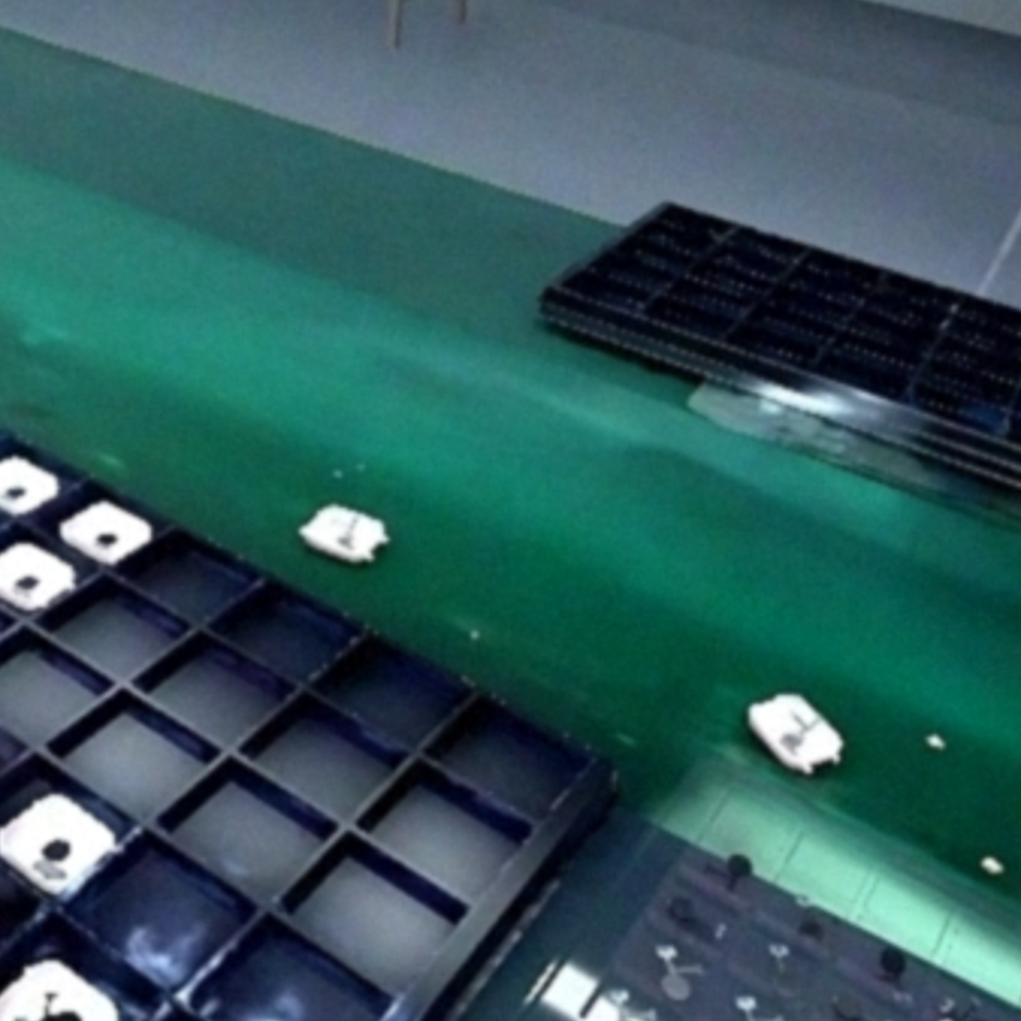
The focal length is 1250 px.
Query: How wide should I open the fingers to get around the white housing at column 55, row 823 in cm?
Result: 4.0
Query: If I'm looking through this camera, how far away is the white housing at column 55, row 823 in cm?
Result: 59.0
